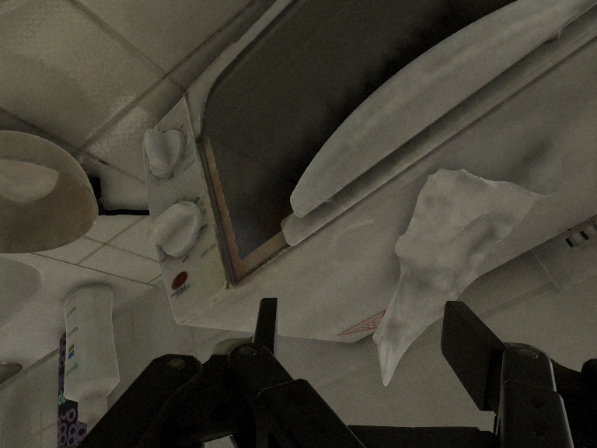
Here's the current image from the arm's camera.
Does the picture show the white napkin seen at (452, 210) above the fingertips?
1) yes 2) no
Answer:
1
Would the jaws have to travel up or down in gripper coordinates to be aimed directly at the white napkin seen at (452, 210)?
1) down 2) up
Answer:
2
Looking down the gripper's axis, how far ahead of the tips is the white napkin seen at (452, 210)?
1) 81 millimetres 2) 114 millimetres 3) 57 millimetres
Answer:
3
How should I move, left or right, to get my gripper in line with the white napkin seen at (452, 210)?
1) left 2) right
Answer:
2
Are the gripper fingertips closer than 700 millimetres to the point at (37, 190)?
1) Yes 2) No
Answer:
1
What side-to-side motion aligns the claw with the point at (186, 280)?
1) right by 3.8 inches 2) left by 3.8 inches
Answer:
2
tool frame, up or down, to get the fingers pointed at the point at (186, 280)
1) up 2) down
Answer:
2
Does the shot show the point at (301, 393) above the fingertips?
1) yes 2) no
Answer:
2
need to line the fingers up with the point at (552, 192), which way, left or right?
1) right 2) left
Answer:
1
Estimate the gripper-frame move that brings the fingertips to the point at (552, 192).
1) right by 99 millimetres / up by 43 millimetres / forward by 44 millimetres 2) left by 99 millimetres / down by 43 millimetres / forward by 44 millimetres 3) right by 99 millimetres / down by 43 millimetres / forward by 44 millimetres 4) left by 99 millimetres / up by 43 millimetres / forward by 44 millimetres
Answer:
1
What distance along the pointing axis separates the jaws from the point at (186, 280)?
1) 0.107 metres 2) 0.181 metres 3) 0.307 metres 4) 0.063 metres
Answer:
1
